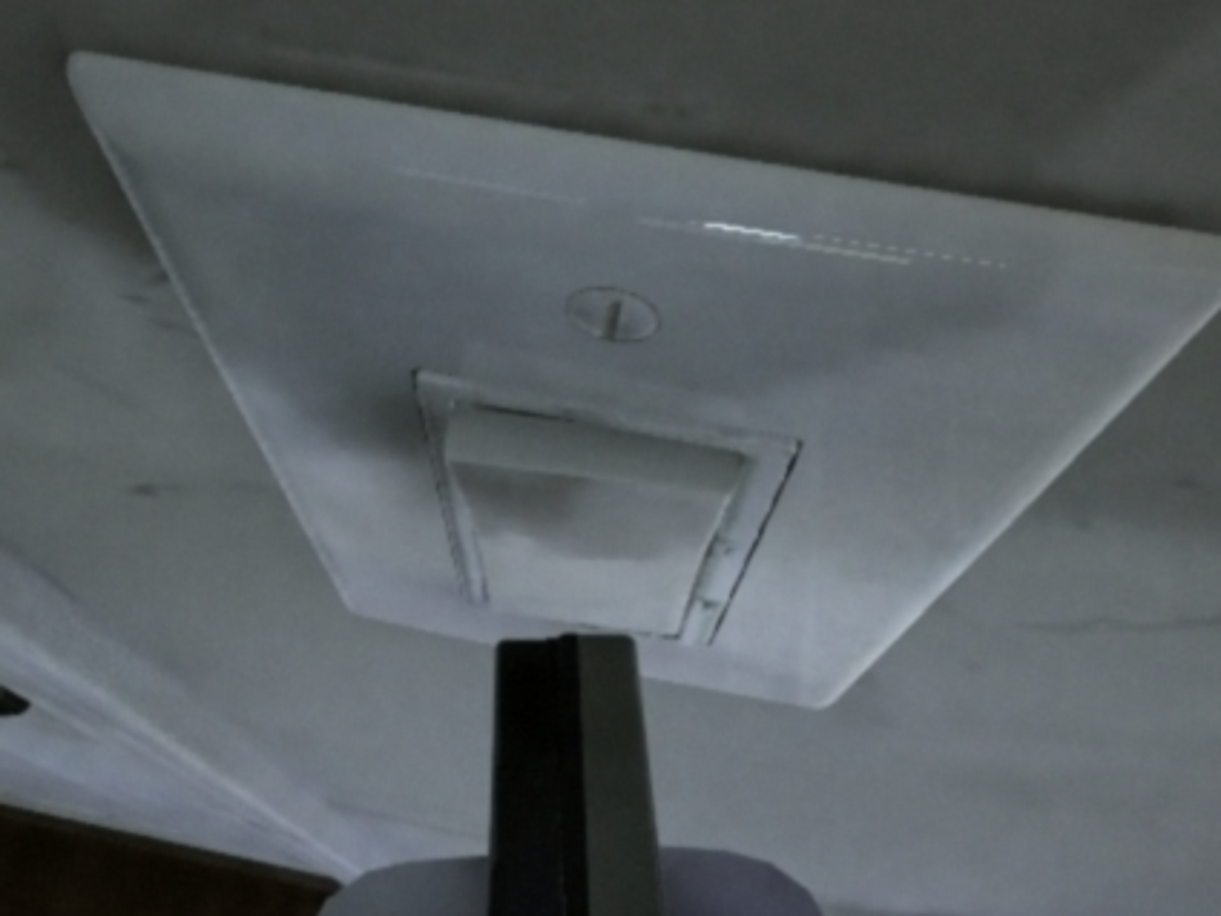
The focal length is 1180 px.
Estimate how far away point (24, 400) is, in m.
0.15
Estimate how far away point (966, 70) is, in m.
0.07
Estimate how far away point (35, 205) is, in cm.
10.6
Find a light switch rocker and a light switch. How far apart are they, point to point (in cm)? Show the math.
Light switch rocker: at (538, 489), depth ≈ 10.9 cm
Light switch: at (593, 291), depth ≈ 8.6 cm
Offset across the image ≈ 1.6 cm
Depth offset = 10.9 - 8.6 = 2.3 cm
Distance = √(offset across the image² + depth offset²) = √(1.6² + 2.3²) = 2.8 cm
